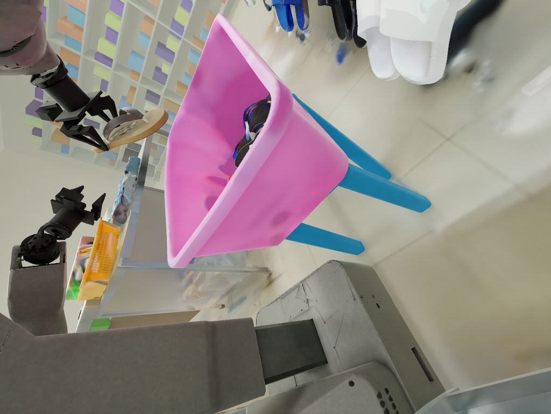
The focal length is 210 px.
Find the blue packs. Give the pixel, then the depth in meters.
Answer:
(128, 191), 0.991 meters

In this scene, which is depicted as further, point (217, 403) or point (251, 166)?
point (217, 403)

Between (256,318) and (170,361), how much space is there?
567 mm

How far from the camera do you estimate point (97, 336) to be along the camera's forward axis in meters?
0.35

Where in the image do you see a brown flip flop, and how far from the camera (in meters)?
(138, 131), 0.498 meters

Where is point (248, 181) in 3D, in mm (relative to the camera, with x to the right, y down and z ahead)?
(-38, -35, 303)

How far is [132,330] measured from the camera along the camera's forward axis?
381 millimetres

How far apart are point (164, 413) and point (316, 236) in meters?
0.50

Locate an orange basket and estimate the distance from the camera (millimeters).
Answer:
(93, 285), 812 millimeters

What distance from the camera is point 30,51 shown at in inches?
9.07

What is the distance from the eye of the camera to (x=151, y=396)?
343 millimetres

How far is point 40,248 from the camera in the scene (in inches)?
20.64

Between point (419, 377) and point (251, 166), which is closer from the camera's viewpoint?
point (251, 166)

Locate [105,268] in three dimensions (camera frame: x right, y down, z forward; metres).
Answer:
(-0.674, 0.245, 0.851)

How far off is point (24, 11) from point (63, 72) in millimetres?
425

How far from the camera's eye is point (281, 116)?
0.25 m

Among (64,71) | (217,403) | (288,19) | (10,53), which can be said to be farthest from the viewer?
(288,19)

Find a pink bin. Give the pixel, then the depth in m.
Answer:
(207, 110), 0.714 m

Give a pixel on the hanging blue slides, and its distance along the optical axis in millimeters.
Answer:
(302, 9), 854 millimeters

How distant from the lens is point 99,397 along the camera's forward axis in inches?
12.25

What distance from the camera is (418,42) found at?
0.42m

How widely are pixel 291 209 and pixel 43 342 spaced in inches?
17.36
